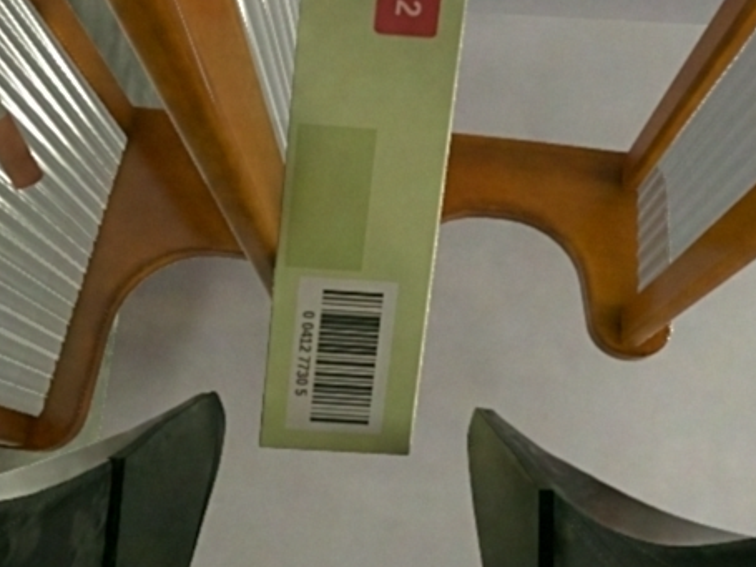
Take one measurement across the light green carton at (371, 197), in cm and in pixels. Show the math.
Actual size ≈ 3.4 cm
Edge pixels: (282, 189), (441, 204)
Size in the image = sqrt((441 - 282)^2 + (204 - 189)^2) = 160 px
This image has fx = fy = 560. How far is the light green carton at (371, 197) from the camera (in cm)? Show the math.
Distance = focal length * actual size / size in the image = 560 * 3.4 / 160 = 11.9 cm
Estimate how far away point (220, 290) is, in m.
0.379
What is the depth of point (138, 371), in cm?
37.3
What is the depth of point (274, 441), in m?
0.126
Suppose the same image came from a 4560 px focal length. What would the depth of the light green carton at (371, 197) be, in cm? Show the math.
Distance = focal length * actual size / size in the image = 4560 * 3.4 / 160 = 96.9 cm
